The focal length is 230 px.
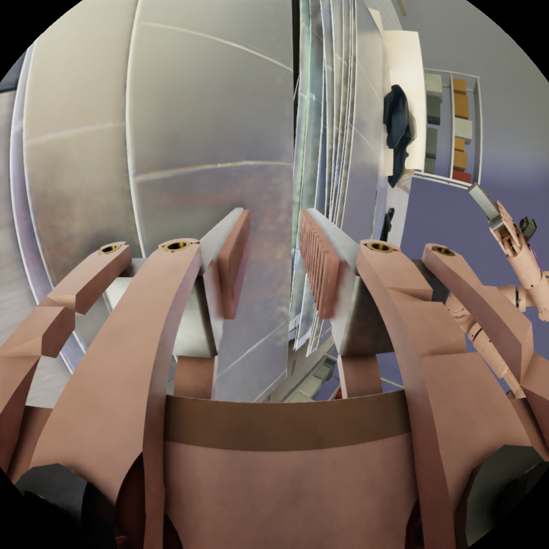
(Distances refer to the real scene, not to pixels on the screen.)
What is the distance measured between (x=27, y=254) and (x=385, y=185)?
398 mm

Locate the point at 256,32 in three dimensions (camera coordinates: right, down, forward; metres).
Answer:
(-0.009, -0.124, 0.071)

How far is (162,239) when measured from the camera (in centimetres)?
8.0

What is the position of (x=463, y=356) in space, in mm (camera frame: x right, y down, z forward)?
(20, 9, 17)

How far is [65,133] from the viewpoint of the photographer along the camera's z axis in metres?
0.04

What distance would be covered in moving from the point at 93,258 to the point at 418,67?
483 mm

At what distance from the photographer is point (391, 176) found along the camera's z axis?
1.136 feet

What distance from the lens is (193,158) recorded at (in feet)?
0.26

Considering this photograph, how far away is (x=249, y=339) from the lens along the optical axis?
0.15m

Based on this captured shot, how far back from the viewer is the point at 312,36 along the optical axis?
10.5cm

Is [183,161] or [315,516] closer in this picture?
[315,516]

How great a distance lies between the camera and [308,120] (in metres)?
0.13

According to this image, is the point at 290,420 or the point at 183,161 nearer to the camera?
the point at 290,420

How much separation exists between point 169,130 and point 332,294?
7.9cm

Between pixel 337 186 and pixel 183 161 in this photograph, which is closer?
pixel 183 161

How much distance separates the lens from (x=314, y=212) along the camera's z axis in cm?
9.5

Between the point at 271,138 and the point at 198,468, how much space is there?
5.11 inches
